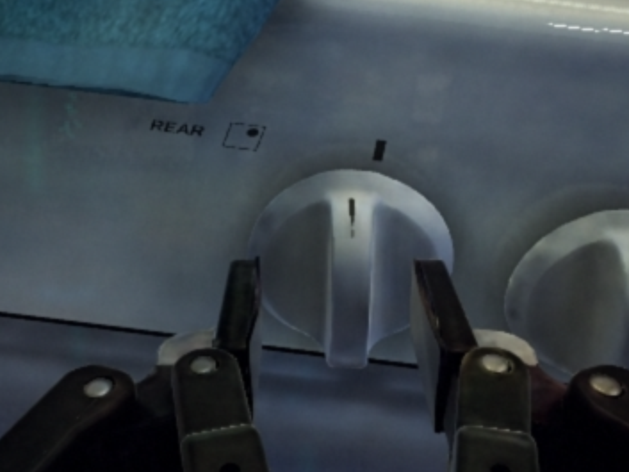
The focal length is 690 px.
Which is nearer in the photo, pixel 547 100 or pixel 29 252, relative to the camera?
pixel 547 100

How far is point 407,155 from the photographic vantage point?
19.2 cm

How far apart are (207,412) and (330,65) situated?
0.102 metres

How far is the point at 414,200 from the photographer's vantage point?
0.599 feet

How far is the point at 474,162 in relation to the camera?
0.632 feet

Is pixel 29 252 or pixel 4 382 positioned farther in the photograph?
pixel 4 382

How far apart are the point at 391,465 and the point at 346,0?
180mm

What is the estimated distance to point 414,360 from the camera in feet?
0.720

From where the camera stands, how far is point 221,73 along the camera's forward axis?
14.5 cm

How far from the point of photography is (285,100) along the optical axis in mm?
186

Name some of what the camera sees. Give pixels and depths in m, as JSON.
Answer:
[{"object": "stove knob", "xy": [620, 292], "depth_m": 0.177}]

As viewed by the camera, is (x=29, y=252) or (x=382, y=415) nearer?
(x=29, y=252)

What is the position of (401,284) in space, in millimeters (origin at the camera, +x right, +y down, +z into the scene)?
(24, 13, 190)

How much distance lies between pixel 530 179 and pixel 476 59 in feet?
0.127

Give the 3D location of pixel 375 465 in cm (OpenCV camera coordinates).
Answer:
(2.4, 9.0, 27.2)

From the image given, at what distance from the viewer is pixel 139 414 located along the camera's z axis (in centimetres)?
12.1

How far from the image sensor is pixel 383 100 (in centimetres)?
18.5
